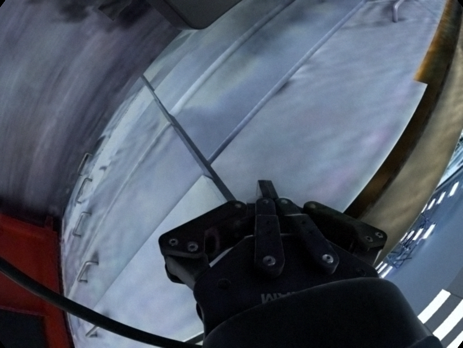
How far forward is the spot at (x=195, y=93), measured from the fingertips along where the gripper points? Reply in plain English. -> For the fingertips to be even with the spot at (x=195, y=93), the arm must advance 173 millimetres.
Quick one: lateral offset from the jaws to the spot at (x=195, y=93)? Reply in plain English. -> Measured sideways from the fingers, the position of the spot at (x=195, y=93) is 89 millimetres to the left.
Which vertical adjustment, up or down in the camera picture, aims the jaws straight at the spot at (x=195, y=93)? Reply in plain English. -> The gripper, to aim squarely at the spot at (x=195, y=93), must move in the image up.
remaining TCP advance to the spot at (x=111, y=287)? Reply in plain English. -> Looking down the gripper's axis, the fingertips are behind the spot at (x=111, y=287) by 13 millimetres.
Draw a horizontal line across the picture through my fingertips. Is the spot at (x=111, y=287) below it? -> Yes.
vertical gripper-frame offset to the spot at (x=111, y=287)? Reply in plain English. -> The end-effector-frame vertical offset from the gripper line to the spot at (x=111, y=287) comes out to 202 millimetres down.
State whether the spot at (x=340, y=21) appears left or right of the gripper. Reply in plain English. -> For alignment with the spot at (x=340, y=21), the direction of travel is right.
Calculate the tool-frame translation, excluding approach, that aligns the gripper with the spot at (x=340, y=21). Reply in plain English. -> In the gripper frame, pointing the fingers straight at the spot at (x=340, y=21) calls for a shift of 124 millimetres to the right and 207 millimetres up.
